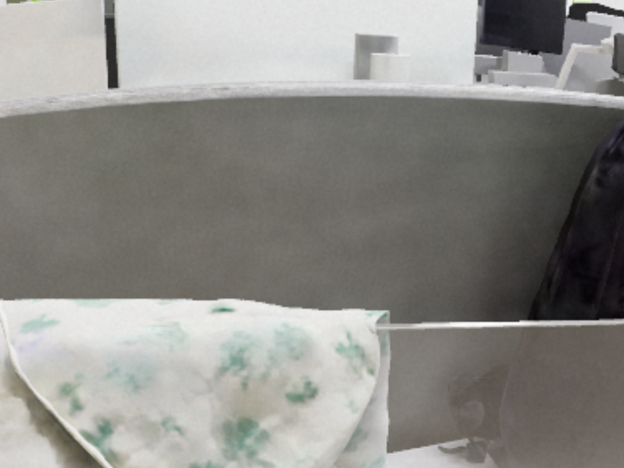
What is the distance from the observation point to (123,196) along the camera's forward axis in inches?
21.06

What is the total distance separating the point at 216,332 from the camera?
17.3cm

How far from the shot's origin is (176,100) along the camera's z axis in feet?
1.695

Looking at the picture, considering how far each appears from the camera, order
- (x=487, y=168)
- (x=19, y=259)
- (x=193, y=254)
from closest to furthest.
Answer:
(x=19, y=259), (x=193, y=254), (x=487, y=168)

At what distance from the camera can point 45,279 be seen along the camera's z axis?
540 mm

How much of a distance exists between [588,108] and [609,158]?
13.3 cm

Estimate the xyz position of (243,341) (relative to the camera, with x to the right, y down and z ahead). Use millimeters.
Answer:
(-19, 30, 175)

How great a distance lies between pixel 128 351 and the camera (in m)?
0.163

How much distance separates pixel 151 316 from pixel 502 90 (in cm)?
52.5

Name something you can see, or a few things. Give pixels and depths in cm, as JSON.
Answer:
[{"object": "green patterned cloth", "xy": [42, 412], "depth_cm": 15.9}]

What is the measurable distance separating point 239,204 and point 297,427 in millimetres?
412

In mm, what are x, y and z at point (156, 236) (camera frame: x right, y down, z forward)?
(-138, 1, 560)

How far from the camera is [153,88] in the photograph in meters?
0.515

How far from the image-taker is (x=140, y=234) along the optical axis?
55.4 cm

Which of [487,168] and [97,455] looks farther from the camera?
[487,168]

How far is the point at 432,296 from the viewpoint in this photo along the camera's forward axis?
68.7cm

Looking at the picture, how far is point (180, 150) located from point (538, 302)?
378 millimetres

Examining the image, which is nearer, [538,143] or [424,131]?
[424,131]
